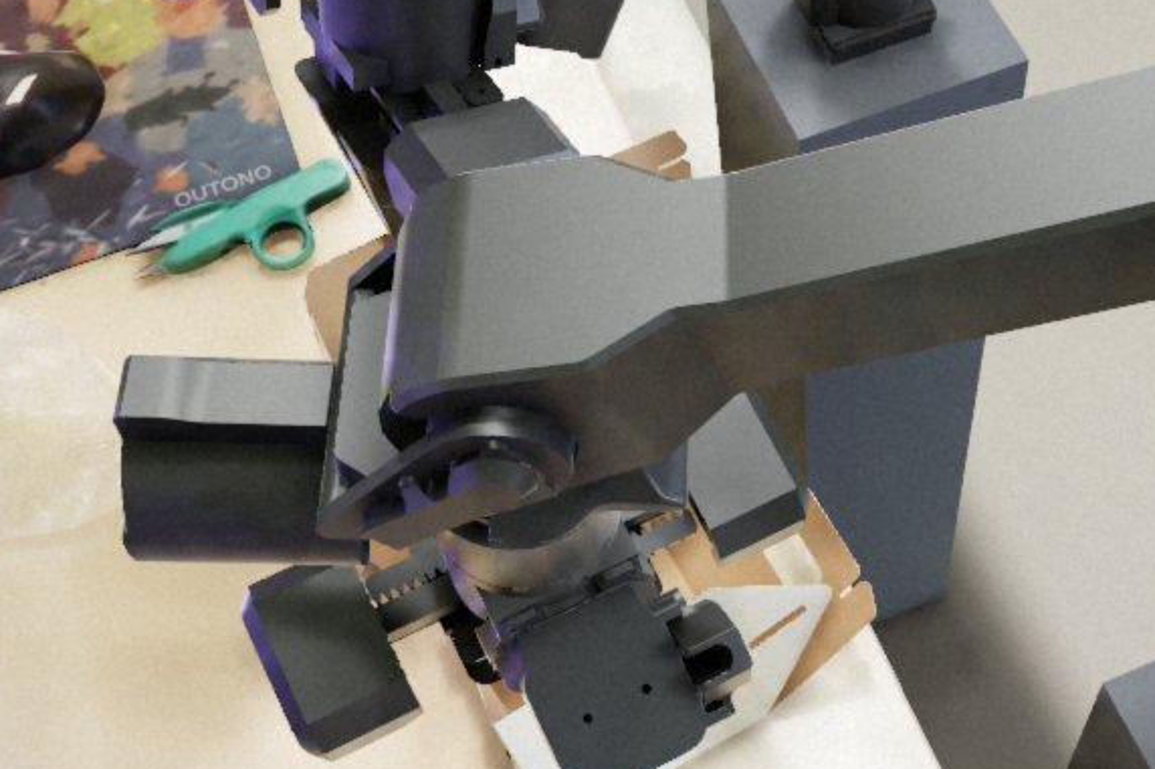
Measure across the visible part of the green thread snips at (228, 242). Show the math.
True size ≈ 9.9 cm
Endpoints: (131, 277), (316, 211)
Apparent size = √((316 − 131)² + (277 − 211)²) = 196 px
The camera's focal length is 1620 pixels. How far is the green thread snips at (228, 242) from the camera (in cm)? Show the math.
Distance from the camera = focal length × true size / apparent size = 1620 × 9.9 / 196 = 81.8 cm
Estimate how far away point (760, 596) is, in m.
0.678
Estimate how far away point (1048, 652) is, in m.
1.518
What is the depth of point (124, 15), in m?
0.927
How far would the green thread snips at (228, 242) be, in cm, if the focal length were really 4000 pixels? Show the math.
Distance from the camera = focal length × true size / apparent size = 4000 × 9.9 / 196 = 202.0 cm
